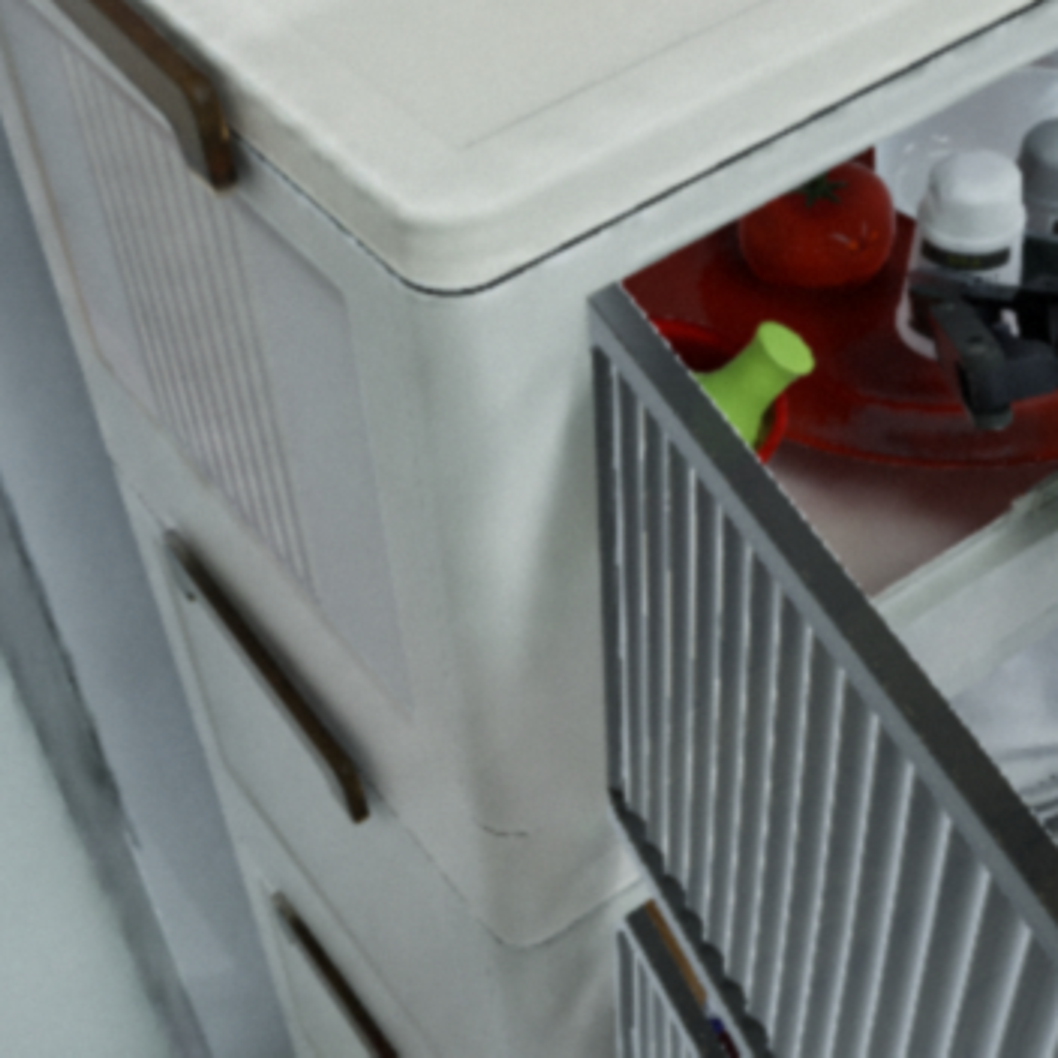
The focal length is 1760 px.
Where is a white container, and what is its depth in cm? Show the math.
Location: (987, 229)
Endpoints: (916, 205), (1024, 222)
Apparent size = √((1024 - 916)² + (222 - 205)²) = 109 px
Real size ≈ 3.7 cm
Distance = focal length · real size / apparent size = 1760 · 3.7 / 109 = 59.7 cm
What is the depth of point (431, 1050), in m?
0.73
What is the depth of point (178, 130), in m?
0.42
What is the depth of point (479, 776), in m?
0.49
